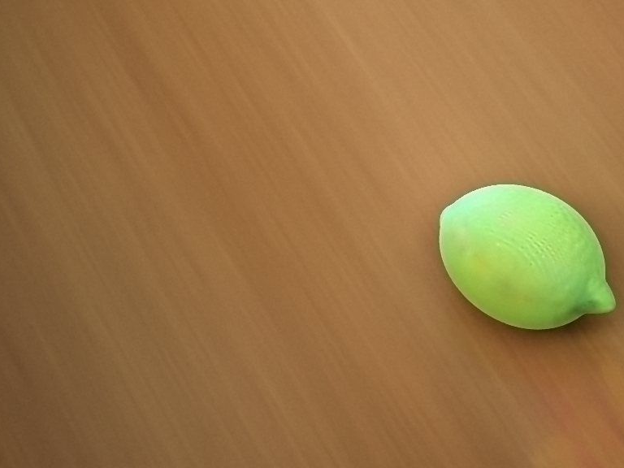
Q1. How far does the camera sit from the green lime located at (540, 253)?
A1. Looks like 0.637 m.

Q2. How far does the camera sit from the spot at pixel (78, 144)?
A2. Looks like 0.734 m.

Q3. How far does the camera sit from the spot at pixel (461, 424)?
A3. Looks like 0.658 m.

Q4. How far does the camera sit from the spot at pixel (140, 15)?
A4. Looks like 0.762 m.

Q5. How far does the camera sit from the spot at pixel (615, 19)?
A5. Looks like 0.734 m.

